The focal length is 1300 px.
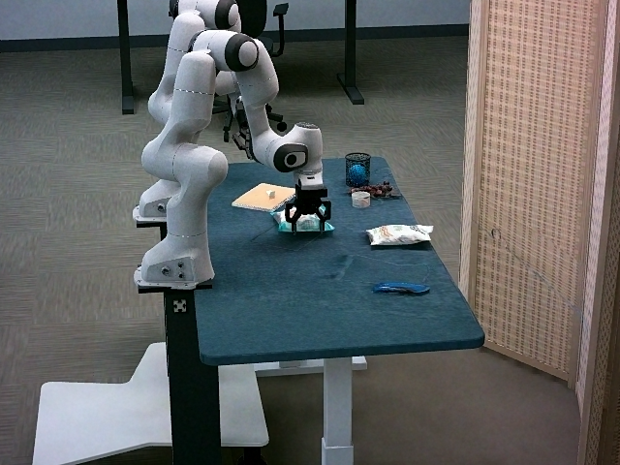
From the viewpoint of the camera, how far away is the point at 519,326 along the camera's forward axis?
4706 mm

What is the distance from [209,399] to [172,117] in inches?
32.55

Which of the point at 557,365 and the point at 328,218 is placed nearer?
the point at 328,218

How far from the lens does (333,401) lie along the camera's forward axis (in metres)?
3.495

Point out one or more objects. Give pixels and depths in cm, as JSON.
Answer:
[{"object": "white snack bag", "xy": [402, 235], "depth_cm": 386.0}, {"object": "blue snack bag", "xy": [386, 289], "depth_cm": 355.7}, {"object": "tan notebook", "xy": [266, 202], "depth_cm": 420.5}, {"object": "black mesh pen cup", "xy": [351, 183], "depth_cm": 439.5}]

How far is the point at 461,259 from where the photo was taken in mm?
5261

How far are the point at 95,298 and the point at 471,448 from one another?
183.4 centimetres

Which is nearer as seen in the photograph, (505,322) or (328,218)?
(328,218)

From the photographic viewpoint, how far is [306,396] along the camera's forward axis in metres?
4.555

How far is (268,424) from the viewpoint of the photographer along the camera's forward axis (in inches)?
172.25

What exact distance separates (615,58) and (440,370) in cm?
151.5

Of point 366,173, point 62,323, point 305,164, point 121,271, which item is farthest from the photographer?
point 121,271

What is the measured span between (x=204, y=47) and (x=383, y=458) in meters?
1.474

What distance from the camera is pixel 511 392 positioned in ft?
15.006

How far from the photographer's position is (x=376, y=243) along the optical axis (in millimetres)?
3856

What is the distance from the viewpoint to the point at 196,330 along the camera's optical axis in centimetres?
365.3

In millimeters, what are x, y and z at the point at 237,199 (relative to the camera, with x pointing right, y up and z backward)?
(-235, 109, -4240)

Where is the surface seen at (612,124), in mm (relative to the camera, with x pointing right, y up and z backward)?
(613, 219, -2640)
